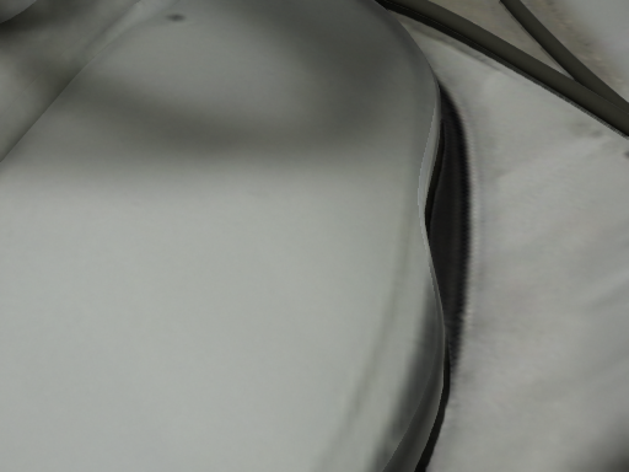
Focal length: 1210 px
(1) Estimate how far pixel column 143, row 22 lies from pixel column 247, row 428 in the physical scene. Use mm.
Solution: Just about 160mm.
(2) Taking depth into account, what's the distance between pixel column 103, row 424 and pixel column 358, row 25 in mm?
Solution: Just about 201mm.
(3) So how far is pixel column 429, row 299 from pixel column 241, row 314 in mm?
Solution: I get 51mm.
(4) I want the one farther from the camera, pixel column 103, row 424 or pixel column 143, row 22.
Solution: Pixel column 143, row 22 is further away.
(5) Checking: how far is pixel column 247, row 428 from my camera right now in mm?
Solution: Depth: 248mm.
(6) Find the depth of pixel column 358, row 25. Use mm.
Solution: The camera is 401mm from pixel column 358, row 25.
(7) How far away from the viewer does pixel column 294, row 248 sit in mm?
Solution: I'd estimate 290mm.
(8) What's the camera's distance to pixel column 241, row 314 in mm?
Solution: The depth is 269mm.
